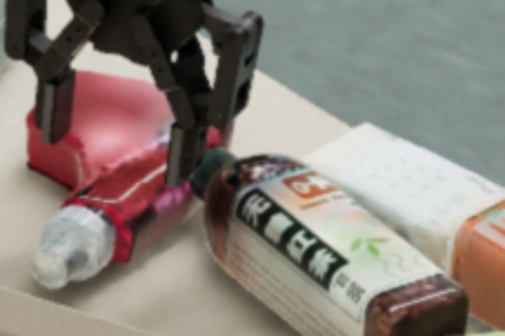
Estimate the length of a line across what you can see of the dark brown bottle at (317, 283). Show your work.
True span ≈ 7.1 cm
Edge pixels: (287, 322), (372, 216)
Span in the image = √((372 - 287)² + (322 - 216)²) = 136 px
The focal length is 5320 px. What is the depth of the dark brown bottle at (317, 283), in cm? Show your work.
Distance = focal length · true span / span in the image = 5320 · 7.1 / 136 = 277.7 cm
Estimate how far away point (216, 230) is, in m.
2.789
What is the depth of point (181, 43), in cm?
271.9
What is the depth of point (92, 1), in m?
2.718
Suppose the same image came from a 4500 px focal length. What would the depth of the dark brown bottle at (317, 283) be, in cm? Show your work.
Distance = focal length · true span / span in the image = 4500 · 7.1 / 136 = 234.9 cm
